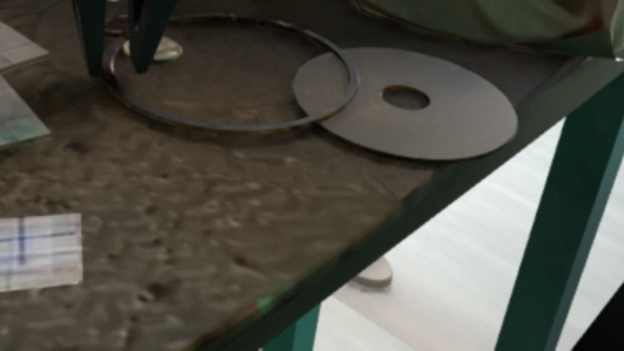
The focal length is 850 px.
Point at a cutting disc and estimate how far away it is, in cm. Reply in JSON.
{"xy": [477, 106], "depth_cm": 32.3}
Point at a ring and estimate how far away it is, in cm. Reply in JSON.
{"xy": [350, 69], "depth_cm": 32.8}
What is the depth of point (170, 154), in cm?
26.6
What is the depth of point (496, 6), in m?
0.380
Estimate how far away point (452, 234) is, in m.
2.023
